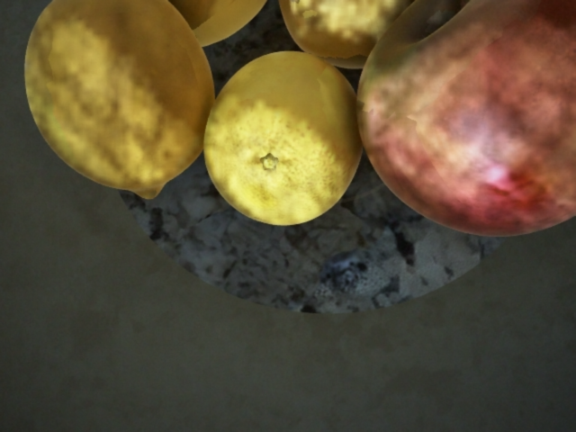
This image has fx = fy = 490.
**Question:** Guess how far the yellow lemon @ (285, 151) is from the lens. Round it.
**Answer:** About 14cm.

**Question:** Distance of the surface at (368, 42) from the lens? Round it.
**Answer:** About 16cm.

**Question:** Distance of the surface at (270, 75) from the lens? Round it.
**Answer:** About 14cm.

